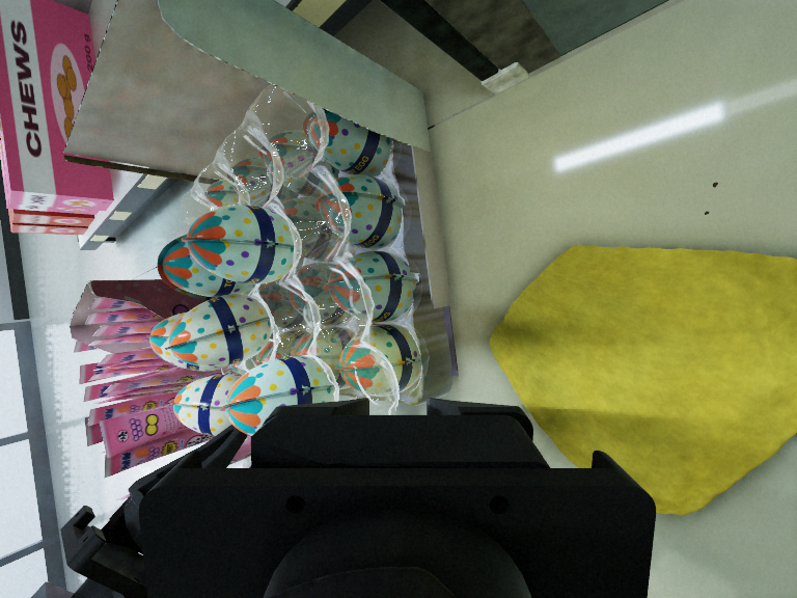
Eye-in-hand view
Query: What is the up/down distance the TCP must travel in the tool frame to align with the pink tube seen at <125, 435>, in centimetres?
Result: Looks like 11.8 cm down.
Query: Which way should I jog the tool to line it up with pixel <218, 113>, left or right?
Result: For pixel <218, 113>, it's left.
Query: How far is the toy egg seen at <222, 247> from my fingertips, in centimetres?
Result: About 13.0 cm straight-line.
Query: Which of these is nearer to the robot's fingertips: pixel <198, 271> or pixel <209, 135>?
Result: The answer is pixel <198, 271>.
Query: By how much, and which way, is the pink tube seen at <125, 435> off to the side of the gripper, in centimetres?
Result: Looks like 29.4 cm to the left.
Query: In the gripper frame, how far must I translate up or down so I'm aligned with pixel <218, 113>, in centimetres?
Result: You'd move 17.6 cm up.
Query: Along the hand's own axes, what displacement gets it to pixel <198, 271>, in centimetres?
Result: The gripper should go 13.2 cm to the left, 6.5 cm up and 6.9 cm forward.
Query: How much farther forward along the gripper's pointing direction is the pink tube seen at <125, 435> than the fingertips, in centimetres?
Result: Estimated 19.3 cm.
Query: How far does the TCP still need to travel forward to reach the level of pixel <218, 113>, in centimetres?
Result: 10.6 cm more.
